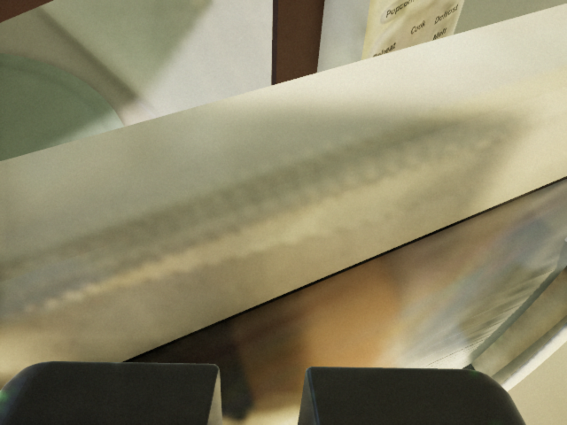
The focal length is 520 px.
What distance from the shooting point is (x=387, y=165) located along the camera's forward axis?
82 millimetres

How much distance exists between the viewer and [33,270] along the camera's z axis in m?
0.067

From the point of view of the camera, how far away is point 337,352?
14.0 centimetres

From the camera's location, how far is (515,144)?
3.77 inches

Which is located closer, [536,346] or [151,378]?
[151,378]

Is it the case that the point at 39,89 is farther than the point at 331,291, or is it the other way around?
the point at 39,89

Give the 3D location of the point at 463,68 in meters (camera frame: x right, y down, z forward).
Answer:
(0.031, -0.025, 0.089)

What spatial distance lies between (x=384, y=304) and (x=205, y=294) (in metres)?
0.056

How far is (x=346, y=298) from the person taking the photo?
11.6 centimetres

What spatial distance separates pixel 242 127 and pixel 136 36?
312 mm

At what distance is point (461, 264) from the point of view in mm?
133

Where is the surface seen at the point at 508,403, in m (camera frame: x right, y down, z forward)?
(0.021, 0.018, 0.049)

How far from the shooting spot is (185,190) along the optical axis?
7.3 centimetres

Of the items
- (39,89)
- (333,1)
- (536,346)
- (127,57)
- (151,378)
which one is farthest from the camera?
(39,89)

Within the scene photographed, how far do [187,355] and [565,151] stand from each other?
0.090 m

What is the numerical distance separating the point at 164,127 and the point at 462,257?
8.4 centimetres

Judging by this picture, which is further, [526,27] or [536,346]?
[536,346]

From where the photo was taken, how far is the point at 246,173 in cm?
7.5

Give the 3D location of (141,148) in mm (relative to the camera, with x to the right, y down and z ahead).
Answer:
(-21, -9, 77)

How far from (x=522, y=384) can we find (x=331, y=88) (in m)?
0.729

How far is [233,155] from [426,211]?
0.045 m

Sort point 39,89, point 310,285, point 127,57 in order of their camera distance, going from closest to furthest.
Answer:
point 310,285 < point 127,57 < point 39,89

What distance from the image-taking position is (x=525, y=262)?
0.515ft
